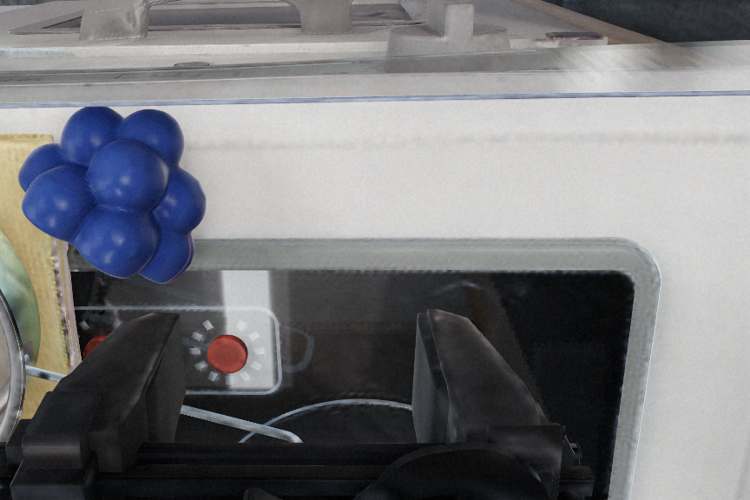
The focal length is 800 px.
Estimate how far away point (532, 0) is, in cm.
54.2
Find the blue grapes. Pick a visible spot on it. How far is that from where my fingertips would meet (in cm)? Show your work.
Where the fingertips would meet: pixel (290, 351), depth ≈ 17.4 cm
Blue grapes: pixel (77, 195), depth ≈ 18.0 cm
Ahead = object depth - fingertip depth = 18.0 - 17.4 = 0.6 cm
Right of the fingertips ≈ -4.8 cm
Down from the fingertips ≈ -3.4 cm
Total distance = sqrt(ahead^2 + right^2 + down^2) = sqrt(0.6^2 + (-4.8)^2 + (-3.4)^2) = 5.9 cm
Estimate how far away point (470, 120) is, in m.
0.211
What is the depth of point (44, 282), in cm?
22.3
